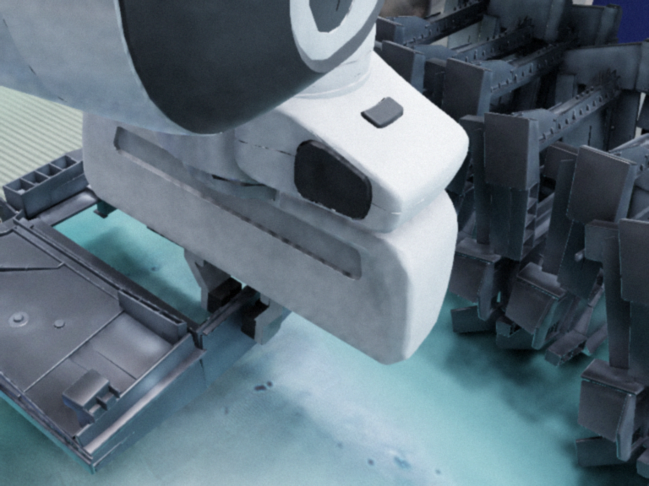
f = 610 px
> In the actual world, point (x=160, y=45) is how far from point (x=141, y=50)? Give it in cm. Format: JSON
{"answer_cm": 0.3}
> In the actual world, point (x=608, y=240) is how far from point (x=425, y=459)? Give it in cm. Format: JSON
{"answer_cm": 15.8}
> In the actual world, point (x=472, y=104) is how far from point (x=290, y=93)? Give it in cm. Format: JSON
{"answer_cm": 23.9}
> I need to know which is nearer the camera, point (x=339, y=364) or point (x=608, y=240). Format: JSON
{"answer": "point (x=608, y=240)"}
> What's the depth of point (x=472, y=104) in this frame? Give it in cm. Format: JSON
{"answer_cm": 35.3}
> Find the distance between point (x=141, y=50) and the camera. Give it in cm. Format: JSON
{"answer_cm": 10.7}
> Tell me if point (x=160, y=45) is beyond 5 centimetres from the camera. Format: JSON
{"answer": true}
